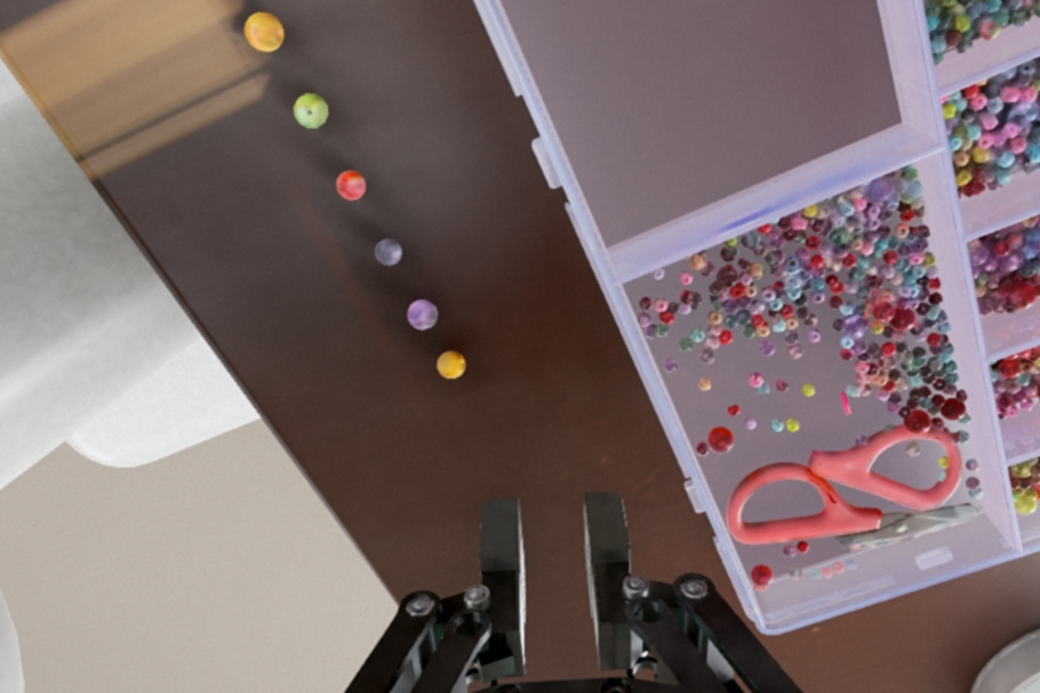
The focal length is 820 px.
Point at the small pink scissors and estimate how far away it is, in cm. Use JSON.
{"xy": [890, 524], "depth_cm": 21.6}
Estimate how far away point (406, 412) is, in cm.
20.0
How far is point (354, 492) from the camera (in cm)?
21.2
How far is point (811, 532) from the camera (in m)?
0.215
